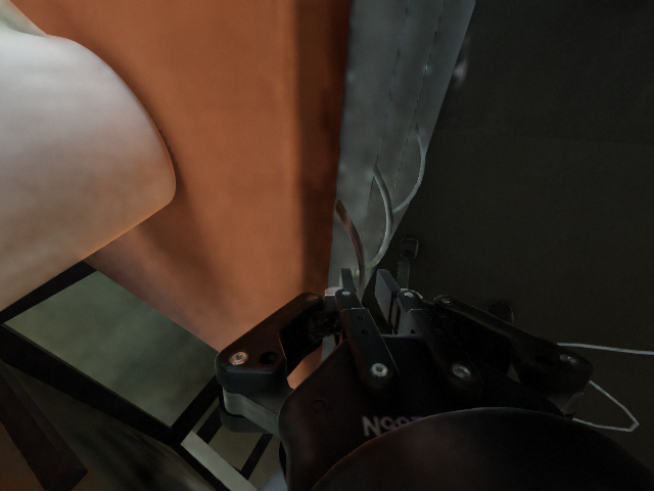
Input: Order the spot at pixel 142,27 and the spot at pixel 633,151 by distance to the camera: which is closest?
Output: the spot at pixel 142,27
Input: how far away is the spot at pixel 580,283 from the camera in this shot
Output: about 22.4 inches
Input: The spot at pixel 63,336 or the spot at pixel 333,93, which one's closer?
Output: the spot at pixel 333,93
